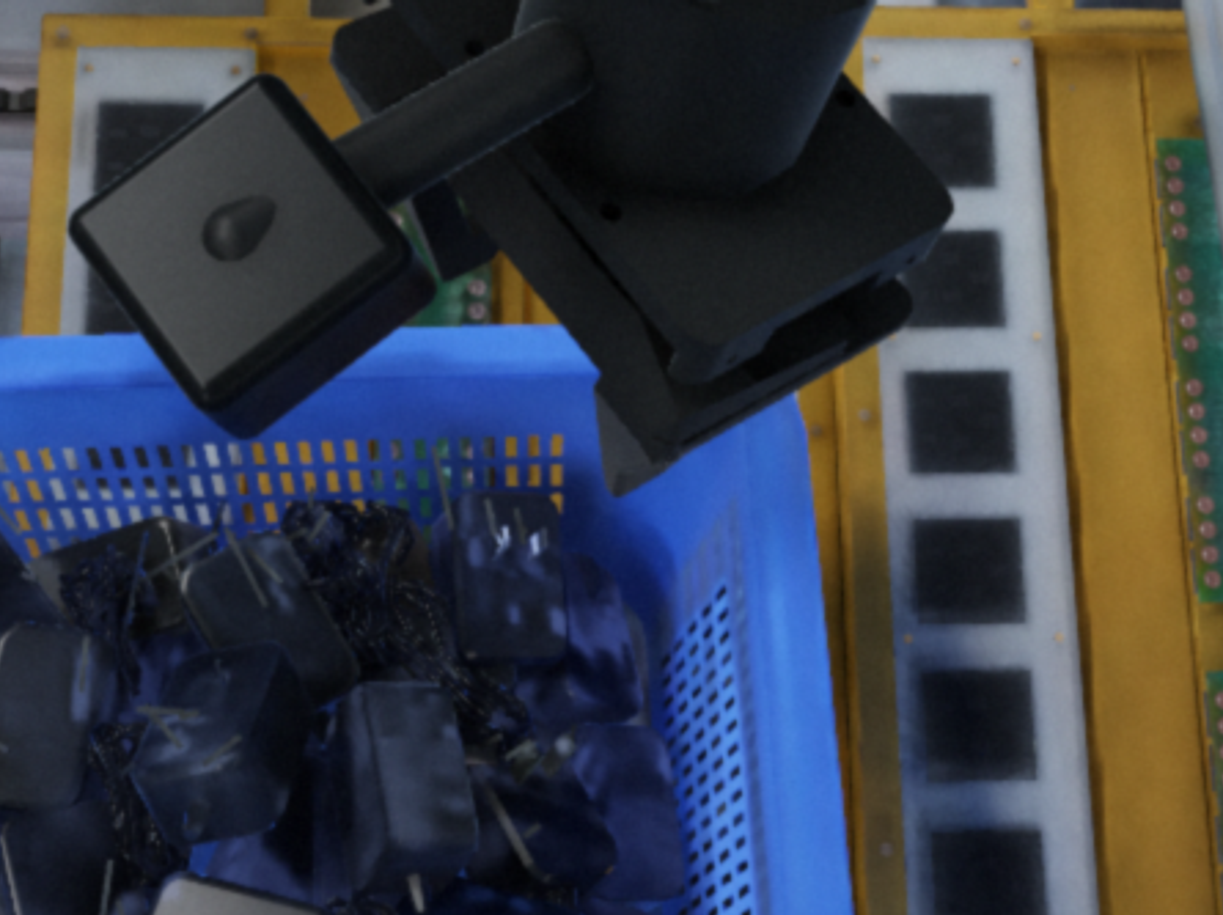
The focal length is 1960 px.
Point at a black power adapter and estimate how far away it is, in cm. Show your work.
Position in the image: (512, 583)
Opposite edges: (492, 489), (506, 664)
Size in pixels = √((506 - 492)² + (664 - 489)²) = 176 px
Actual size ≈ 5.9 cm
Depth = focal length × actual size / size in pixels = 1960 × 5.9 / 176 = 65.7 cm
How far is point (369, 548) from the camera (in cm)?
63.1
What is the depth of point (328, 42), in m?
0.77
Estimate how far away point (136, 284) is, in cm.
30.2
